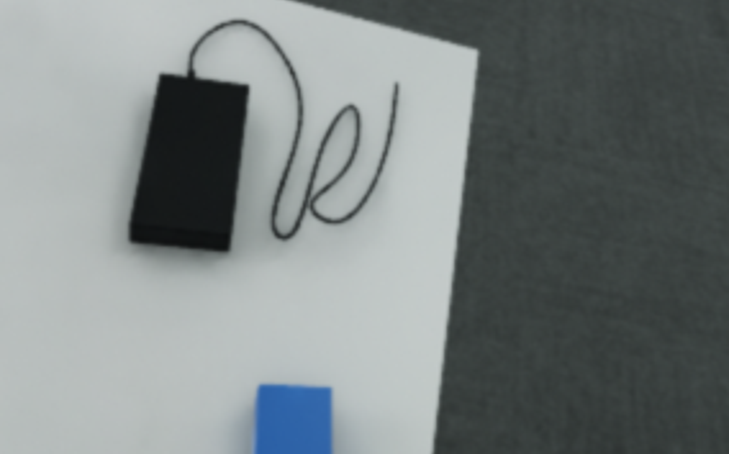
> For this image, determine the depth of the laptop charger at [201, 111]. Report lengths in cm. Just the number.
90.8
> For this image, determine the depth of the spot at pixel [563, 93]. Report lengths in cm. Just the number.
214.6
> For this image, determine the depth of the blue box at [293, 437]. Report lengths in cm. Just the number.
74.0
> For this image, determine the depth of the spot at pixel [414, 421]. Report lengths in cm. Just the number.
80.4
> For this image, determine the depth of the spot at pixel [625, 168]. Report lengths in cm. Just the number.
205.0
> For this image, determine the depth of the spot at pixel [214, 234]. Report lengths in cm. Just the number.
83.5
> Quick one: depth of the spot at pixel [501, 114]? Report lengths in cm. Just the number.
207.0
> Distance of the spot at pixel [8, 16] from the lens? Report lengths in cm. Just the number.
96.9
